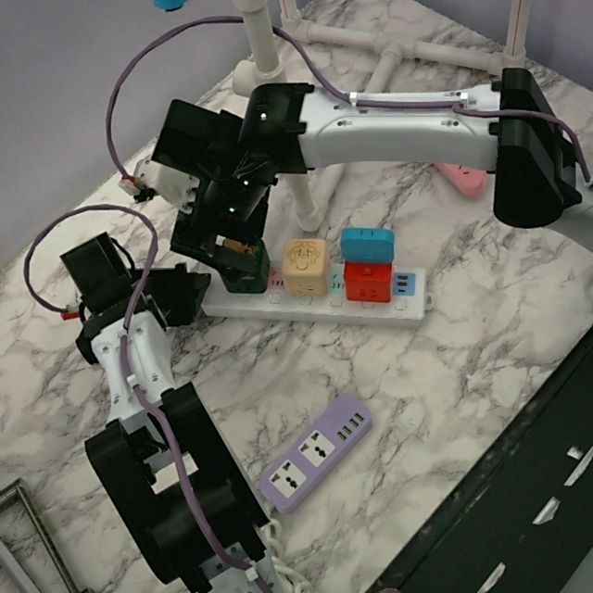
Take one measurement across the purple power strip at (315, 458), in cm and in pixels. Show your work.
True size ≈ 5.5 cm
Opposite edges: (296, 441), (330, 472)
Size in pixels = √((330 - 296)² + (472 - 441)²) = 46 px
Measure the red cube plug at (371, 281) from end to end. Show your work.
True size ≈ 6.1 cm
Opposite edges: (343, 281), (392, 281)
Size in pixels = 392 - 343 = 49 px
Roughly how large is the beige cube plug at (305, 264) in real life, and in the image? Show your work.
True size ≈ 7.7 cm
Opposite edges: (305, 239), (305, 296)
Size in pixels = 296 - 239 = 57 px
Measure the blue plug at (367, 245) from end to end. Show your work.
True size ≈ 6.6 cm
Opposite edges: (340, 244), (394, 246)
Size in pixels = √((394 - 340)² + (246 - 244)²) = 54 px
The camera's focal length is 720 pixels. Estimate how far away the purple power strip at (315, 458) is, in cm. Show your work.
Distance from the camera = focal length · true size / size in pixels = 720 · 5.5 / 46 = 86.1 cm
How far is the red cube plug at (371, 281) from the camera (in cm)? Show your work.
Distance from the camera = focal length · true size / size in pixels = 720 · 6.1 / 49 = 89.6 cm
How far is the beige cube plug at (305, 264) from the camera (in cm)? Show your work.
Distance from the camera = focal length · true size / size in pixels = 720 · 7.7 / 57 = 97.3 cm
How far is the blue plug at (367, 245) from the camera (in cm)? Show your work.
Distance from the camera = focal length · true size / size in pixels = 720 · 6.6 / 54 = 88.0 cm
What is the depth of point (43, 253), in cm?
109.4
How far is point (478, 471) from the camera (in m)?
0.865
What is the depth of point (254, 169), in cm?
67.4
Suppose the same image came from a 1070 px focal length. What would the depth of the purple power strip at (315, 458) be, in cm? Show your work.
Distance from the camera = focal length · true size / size in pixels = 1070 · 5.5 / 46 = 127.9 cm
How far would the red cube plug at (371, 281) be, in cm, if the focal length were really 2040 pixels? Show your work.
Distance from the camera = focal length · true size / size in pixels = 2040 · 6.1 / 49 = 254.0 cm
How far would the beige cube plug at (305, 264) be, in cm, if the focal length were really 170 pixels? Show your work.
Distance from the camera = focal length · true size / size in pixels = 170 · 7.7 / 57 = 23.0 cm
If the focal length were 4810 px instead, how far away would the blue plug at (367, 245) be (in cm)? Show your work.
Distance from the camera = focal length · true size / size in pixels = 4810 · 6.6 / 54 = 587.9 cm
